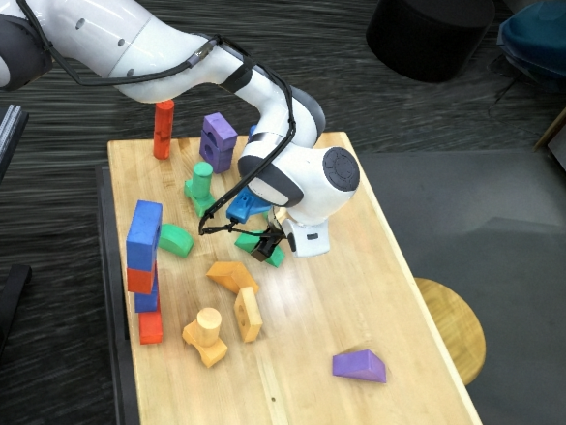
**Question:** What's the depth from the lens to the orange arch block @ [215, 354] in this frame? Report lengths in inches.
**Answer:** 34.5

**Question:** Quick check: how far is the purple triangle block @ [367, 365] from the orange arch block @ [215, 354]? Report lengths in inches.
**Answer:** 10.6

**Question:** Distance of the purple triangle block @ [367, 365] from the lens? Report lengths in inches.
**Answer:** 36.0

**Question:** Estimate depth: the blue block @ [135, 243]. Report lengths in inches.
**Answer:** 28.2

